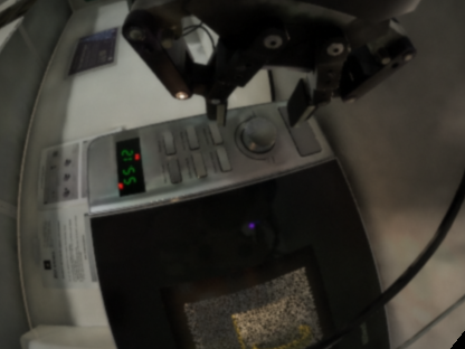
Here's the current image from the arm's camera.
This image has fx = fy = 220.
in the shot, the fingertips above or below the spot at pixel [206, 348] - above
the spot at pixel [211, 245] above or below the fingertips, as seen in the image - below
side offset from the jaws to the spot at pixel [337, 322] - right 71 millimetres
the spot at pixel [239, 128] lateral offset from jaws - left 9 millimetres
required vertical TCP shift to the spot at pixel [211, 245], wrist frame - down 98 millimetres
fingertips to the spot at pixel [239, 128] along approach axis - 39 millimetres
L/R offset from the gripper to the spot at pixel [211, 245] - left 36 millimetres
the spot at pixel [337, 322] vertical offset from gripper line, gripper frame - down 180 millimetres
